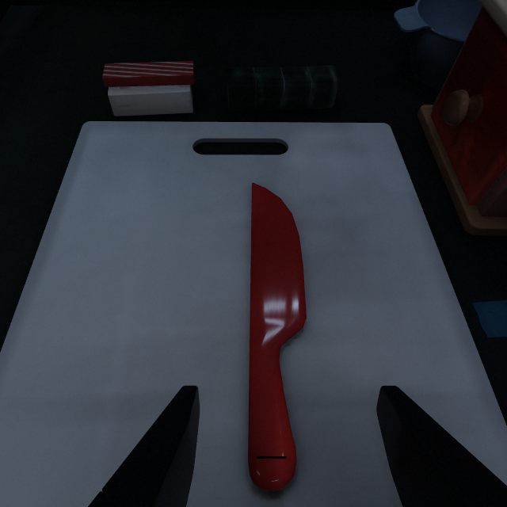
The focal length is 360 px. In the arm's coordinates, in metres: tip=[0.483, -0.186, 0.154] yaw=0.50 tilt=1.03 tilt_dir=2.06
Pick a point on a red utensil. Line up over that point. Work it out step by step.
Red utensil: pixel (275, 304)
Going straight down, the gripper lands at: (267, 439)
Error right in the picture ≈ 0.006 m
Error up in the picture ≈ 0.074 m
Picture right, in the arm's axes = (cos(yaw), sin(yaw)) = (cos(0.50), sin(0.50)) = (0.878, 0.479)
Picture up, in the arm's axes = (-sin(yaw), cos(yaw)) = (-0.479, 0.878)
Move = error right × picture right + error up × picture up = 0.006 × (0.878, 0.479) + 0.074 × (-0.479, 0.878) = (-0.030, 0.068) m
Goal = tip + move = (0.483, -0.186) + (-0.030, 0.068) = (0.453, -0.118) m
Length of the move = √((-0.030)² + 0.068²) = 0.074 m
Lined up already (within 0.02 m)? 0.074 ≥ 0.02, so no
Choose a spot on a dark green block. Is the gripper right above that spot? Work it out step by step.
Dark green block: pixel (259, 92)
Going straight down, the gripper lands at: (267, 439)
Error right in the picture ≈ -0.003 m
Error up in the picture ≈ 0.278 m
Picture right, in the arm's axes = (cos(yaw), sin(yaw)) = (cos(0.50), sin(0.50)) = (0.878, 0.479)
Picture up, in the arm's axes = (-sin(yaw), cos(yaw)) = (-0.479, 0.878)
Move = error right × picture right + error up × picture up = -0.003 × (0.878, 0.479) + 0.278 × (-0.479, 0.878) = (-0.136, 0.243) m
Goal = tip + move = (0.483, -0.186) + (-0.136, 0.243) = (0.347, 0.057) m
Length of the move = √((-0.136)² + 0.243²) = 0.278 m
Lined up (within 0.02 m)? 0.278 ≥ 0.02, so no
